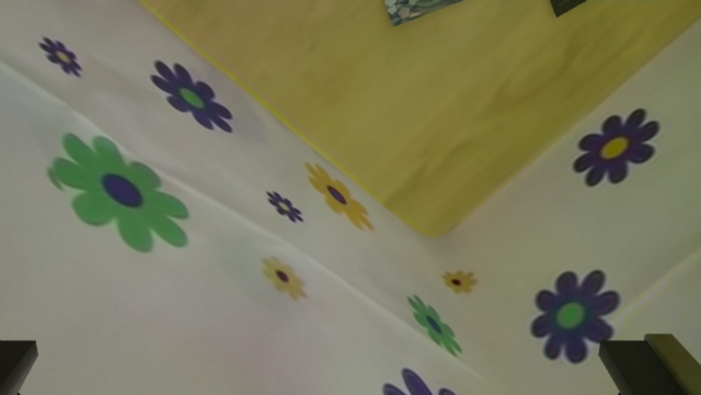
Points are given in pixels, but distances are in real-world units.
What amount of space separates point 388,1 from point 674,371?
42.2cm

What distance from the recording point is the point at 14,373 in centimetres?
10.6

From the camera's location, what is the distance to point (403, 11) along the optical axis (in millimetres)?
498

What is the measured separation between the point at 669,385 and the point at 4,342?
0.103 metres

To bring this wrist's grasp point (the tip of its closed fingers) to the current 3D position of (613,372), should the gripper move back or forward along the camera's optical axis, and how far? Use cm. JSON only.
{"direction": "back", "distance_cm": 2.7}

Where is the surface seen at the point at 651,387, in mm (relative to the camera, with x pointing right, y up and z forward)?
(44, -28, 101)

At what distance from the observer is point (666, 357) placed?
10.7 cm

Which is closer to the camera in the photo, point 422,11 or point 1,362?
point 1,362

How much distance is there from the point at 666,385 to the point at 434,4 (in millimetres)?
431

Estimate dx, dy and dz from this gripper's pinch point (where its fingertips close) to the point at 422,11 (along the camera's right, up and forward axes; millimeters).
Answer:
(57, 159, 366)

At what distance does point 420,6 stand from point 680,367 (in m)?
0.425

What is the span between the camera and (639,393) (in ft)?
0.329

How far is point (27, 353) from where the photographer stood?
11.0 centimetres

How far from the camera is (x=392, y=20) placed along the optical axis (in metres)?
0.500

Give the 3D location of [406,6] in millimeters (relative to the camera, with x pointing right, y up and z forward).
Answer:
(40, 136, 496)

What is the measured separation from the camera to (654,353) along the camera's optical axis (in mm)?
110

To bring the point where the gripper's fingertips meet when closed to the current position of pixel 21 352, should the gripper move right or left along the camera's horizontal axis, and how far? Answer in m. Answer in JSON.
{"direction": "left", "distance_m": 0.046}

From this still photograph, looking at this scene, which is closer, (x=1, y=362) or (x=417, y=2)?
(x=1, y=362)

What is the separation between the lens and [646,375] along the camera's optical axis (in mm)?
104

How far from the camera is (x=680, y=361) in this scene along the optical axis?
106 mm

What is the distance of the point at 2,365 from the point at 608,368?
9.4cm

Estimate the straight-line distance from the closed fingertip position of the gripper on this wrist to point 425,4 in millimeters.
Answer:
403

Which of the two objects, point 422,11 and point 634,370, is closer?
point 634,370

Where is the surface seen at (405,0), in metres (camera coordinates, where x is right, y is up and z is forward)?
(0.039, 0.139, 0.493)
